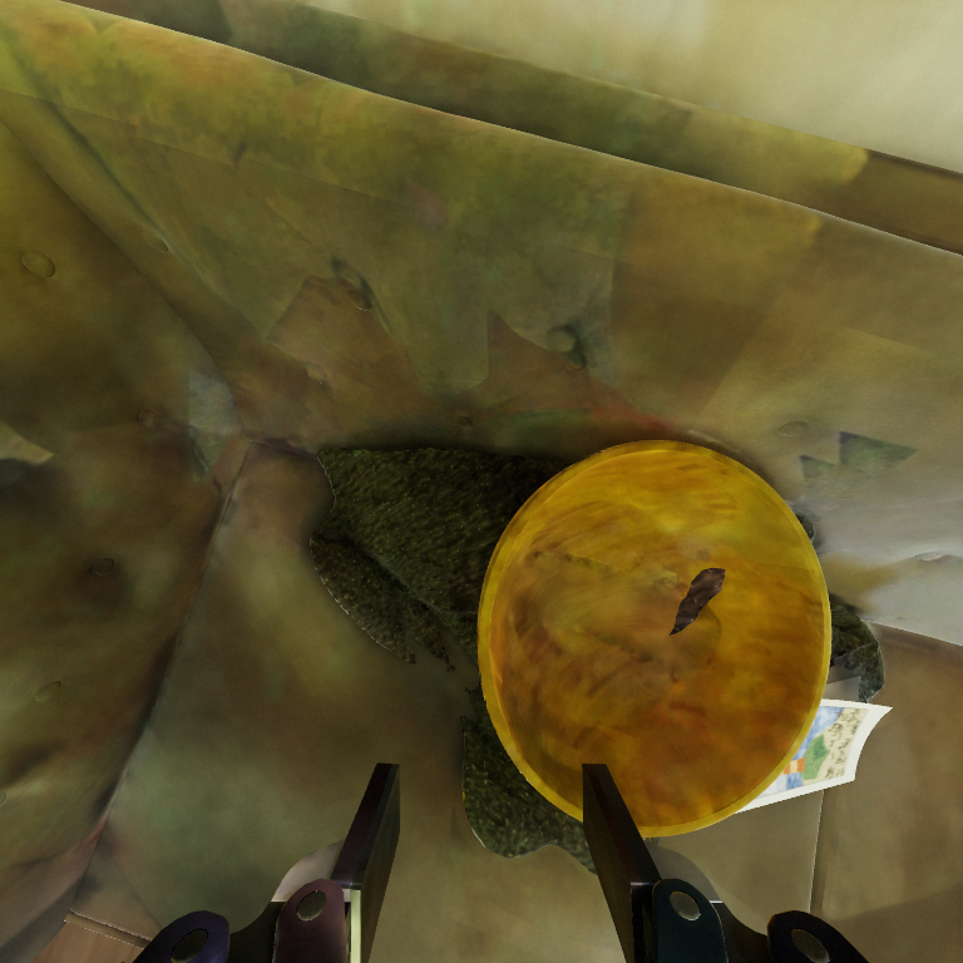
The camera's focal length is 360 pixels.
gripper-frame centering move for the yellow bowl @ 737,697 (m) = 0.22 right / 0.08 down
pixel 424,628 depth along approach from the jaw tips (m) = 0.30
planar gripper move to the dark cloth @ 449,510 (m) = 0.04 left / 0.09 up
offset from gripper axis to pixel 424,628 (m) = 0.07 left / 0.05 down
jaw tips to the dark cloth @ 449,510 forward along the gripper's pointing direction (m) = 0.25
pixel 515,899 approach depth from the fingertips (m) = 0.29
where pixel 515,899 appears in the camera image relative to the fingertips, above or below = below
